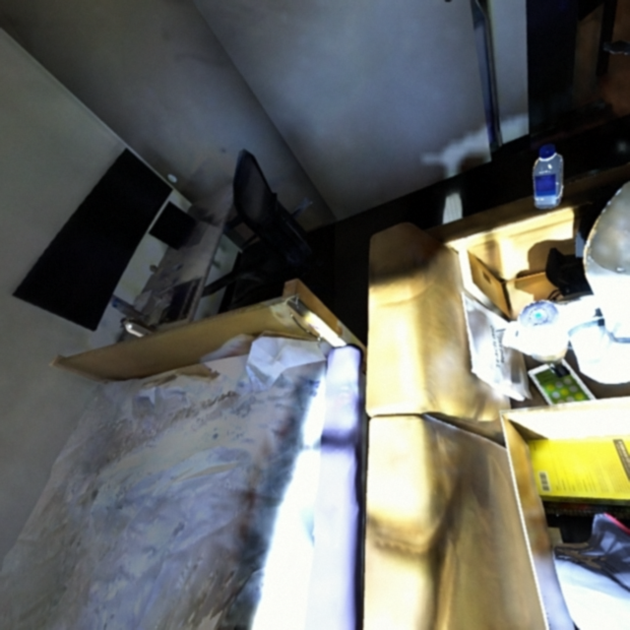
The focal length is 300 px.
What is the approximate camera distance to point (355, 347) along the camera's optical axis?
938 mm

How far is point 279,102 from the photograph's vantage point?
1.83 metres

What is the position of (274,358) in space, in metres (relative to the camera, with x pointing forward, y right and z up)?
(0.988, -0.135, -0.144)

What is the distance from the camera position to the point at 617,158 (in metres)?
1.54

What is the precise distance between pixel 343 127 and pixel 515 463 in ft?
6.52

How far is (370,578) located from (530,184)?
2.07 meters

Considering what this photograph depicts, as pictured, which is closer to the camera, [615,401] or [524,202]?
[615,401]

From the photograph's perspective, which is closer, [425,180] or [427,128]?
[427,128]

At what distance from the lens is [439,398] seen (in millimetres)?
664

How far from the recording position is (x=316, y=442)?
827 mm

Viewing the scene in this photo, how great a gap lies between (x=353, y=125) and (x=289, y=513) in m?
2.07

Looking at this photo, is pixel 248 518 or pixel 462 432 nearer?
pixel 462 432

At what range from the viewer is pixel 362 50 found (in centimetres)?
157.5

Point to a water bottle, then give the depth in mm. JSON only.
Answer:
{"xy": [549, 168], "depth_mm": 764}

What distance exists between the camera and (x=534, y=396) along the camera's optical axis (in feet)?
2.87

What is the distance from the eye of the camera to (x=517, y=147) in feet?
6.15

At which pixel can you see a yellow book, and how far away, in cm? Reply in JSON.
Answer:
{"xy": [559, 470], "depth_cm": 71.7}

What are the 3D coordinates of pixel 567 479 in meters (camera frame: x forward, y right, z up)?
(0.696, 0.586, -0.383)

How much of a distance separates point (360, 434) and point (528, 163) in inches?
77.70
